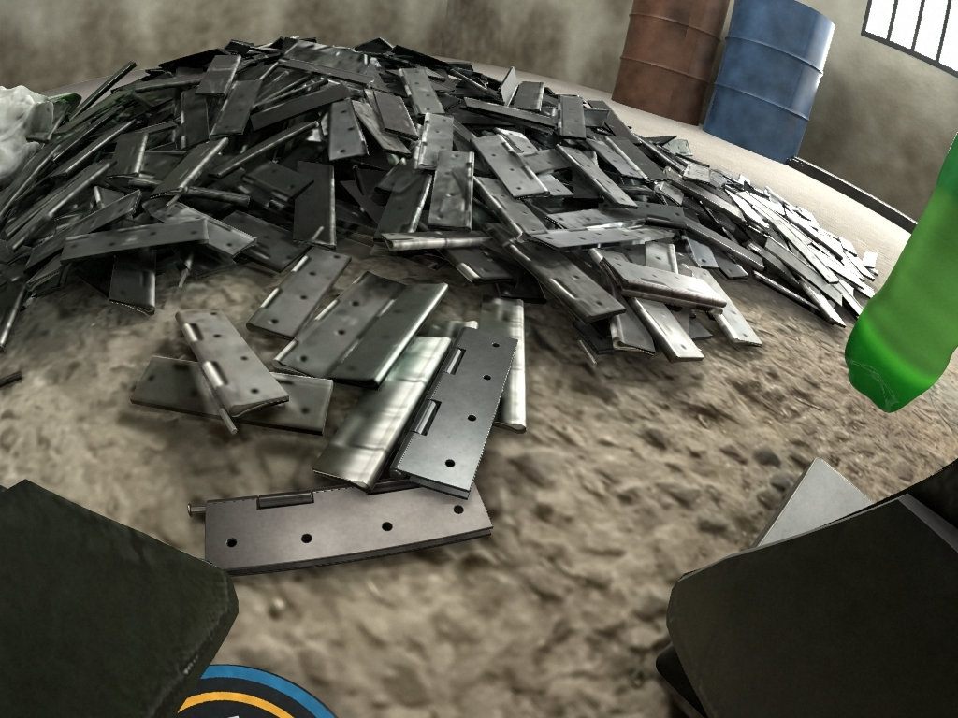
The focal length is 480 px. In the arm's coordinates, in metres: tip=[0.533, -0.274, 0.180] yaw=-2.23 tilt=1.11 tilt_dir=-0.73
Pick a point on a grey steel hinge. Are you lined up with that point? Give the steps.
Grey steel hinge: at (455, 459)
Spot straight below the gripper: (417, 695)
Error right in the picture ≈ 0.008 m
Error up in the picture ≈ 0.102 m
Picture right, in the arm's axes = (cos(yaw), sin(yaw)) = (cos(-2.23), sin(-2.23)) = (-0.612, -0.790)
Picture up, in the arm's axes = (-sin(yaw), cos(yaw)) = (0.790, -0.612)
Move = error right · picture right + error up · picture up = 0.008 · (-0.612, -0.790) + 0.102 · (0.790, -0.612) = (0.076, -0.069) m
Target = tip + move = (0.533, -0.274) + (0.076, -0.069) = (0.609, -0.343) m
Length of the move = √(0.076² + (-0.069)²) = 0.103 m
Lined up (within 0.02 m)? 0.103 ≥ 0.02, so no
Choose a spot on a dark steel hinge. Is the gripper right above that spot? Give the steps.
Dark steel hinge: at (255, 539)
Spot straight below the gripper: (417, 695)
Error right in the picture ≈ -0.071 m
Error up in the picture ≈ 0.051 m
Picture right, in the arm's axes = (cos(yaw), sin(yaw)) = (cos(-2.23), sin(-2.23)) = (-0.612, -0.790)
Picture up, in the arm's axes = (-sin(yaw), cos(yaw)) = (0.790, -0.612)
Move = error right · picture right + error up · picture up = -0.071 · (-0.612, -0.790) + 0.051 · (0.790, -0.612) = (0.084, 0.025) m
Target = tip + move = (0.533, -0.274) + (0.084, 0.025) = (0.617, -0.249) m
Length of the move = √(0.084² + 0.025²) = 0.088 m
Lined up (within 0.02 m)? 0.088 ≥ 0.02, so no
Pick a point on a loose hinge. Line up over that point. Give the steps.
Loose hinge: at (356, 458)
Spot straight below the gripper: (417, 695)
Error right in the picture ≈ -0.036 m
Error up in the picture ≈ 0.100 m
Picture right, in the arm's axes = (cos(yaw), sin(yaw)) = (cos(-2.23), sin(-2.23)) = (-0.612, -0.790)
Picture up, in the arm's axes = (-sin(yaw), cos(yaw)) = (0.790, -0.612)
Move = error right · picture right + error up · picture up = -0.036 · (-0.612, -0.790) + 0.100 · (0.790, -0.612) = (0.101, -0.033) m
Target = tip + move = (0.533, -0.274) + (0.101, -0.033) = (0.634, -0.307) m
Length of the move = √(0.101² + (-0.033)²) = 0.106 m
Already lined up (within 0.02 m)? 0.106 ≥ 0.02, so no
